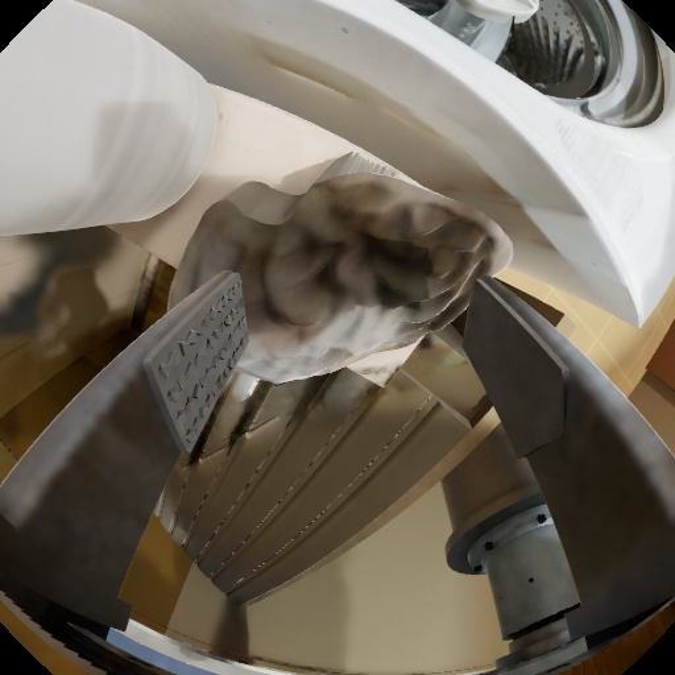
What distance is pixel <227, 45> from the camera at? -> 153 millimeters
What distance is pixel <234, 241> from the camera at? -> 106 millimeters
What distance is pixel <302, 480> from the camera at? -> 242 millimeters
